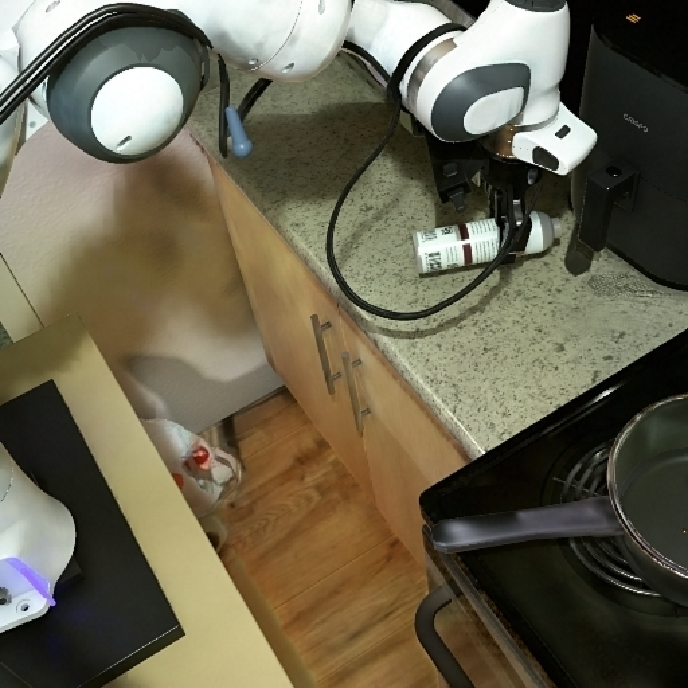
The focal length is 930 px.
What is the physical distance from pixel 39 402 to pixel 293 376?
0.788 meters

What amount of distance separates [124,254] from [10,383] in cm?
49.4

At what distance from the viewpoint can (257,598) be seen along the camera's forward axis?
1944 millimetres

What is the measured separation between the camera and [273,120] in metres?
1.467

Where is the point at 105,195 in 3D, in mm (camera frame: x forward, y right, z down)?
(1580, -406, -253)

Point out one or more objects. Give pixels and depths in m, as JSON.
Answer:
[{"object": "wooden cabinet door", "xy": [384, 405], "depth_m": 1.402}]

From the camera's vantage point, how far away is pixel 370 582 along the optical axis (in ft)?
6.349

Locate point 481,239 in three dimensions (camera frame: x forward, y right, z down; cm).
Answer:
(115.4, 17.1, -12.9)

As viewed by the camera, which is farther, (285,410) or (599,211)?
(285,410)

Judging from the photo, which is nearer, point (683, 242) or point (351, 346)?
point (683, 242)

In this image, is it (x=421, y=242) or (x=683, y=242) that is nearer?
(x=683, y=242)

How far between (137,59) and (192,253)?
115.5 centimetres

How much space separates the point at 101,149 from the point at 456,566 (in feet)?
1.831

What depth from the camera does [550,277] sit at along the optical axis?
1194mm

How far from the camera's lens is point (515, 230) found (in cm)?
107.1

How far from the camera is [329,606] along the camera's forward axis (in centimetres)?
191.3

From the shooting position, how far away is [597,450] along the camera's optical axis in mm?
954

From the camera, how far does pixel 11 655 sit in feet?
3.195
